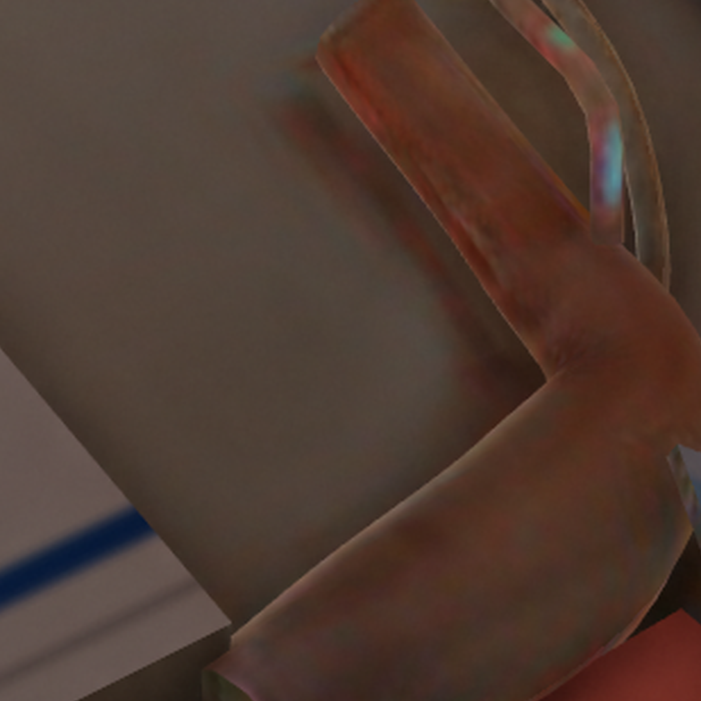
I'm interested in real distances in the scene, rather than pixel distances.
1. I want to know how far point (x=291, y=681) is from point (x=48, y=543). Tell me briefly.
It's about 30 millimeters.
2. Are the camera and point (x=66, y=443) more than 300 millimeters apart?
Yep.
3. What's the distance from my viewpoint to point (x=48, y=543)? Tell me briefly.
Depth: 517 millimeters.
4. What's the as-the-crow-flies distance from point (x=615, y=640) to point (x=66, y=443)? Tell me briefly.
About 59 millimeters, straight-line.
5. From the camera, how far is point (x=32, y=491)? Tell me briefly.
Estimated at 522 millimeters.
6. Find the distance between point (x=615, y=640) and the camera. Tell me briefly.
The camera is 525 millimeters from point (x=615, y=640).
7. Please determine how far apart point (x=237, y=668) and point (x=32, y=491) are. Tell me briefly.
My estimate is 30 millimeters.
8. how far away is point (x=291, y=681) from the camera in this shot
Tell me briefly.
Depth: 506 millimeters.
